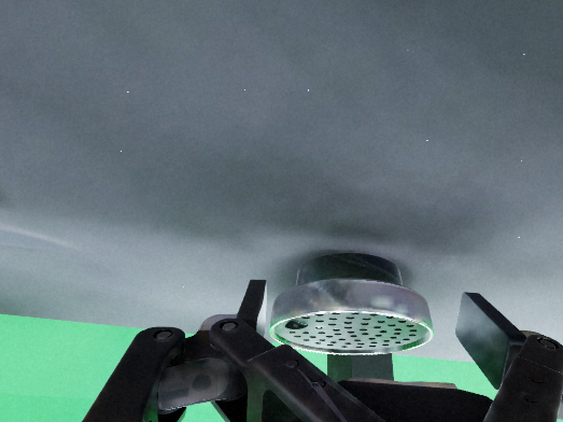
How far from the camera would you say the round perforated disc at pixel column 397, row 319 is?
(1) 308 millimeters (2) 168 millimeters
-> (2)
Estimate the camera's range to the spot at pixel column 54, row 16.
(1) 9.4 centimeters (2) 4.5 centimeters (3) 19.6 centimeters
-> (1)
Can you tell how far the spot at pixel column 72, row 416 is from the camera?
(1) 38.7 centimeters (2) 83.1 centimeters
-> (1)
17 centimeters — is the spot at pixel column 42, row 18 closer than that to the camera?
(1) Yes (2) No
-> (1)
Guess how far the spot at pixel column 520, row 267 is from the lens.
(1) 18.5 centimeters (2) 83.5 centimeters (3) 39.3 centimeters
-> (1)
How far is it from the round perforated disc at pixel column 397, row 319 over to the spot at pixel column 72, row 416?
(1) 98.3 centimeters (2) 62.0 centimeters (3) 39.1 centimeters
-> (3)
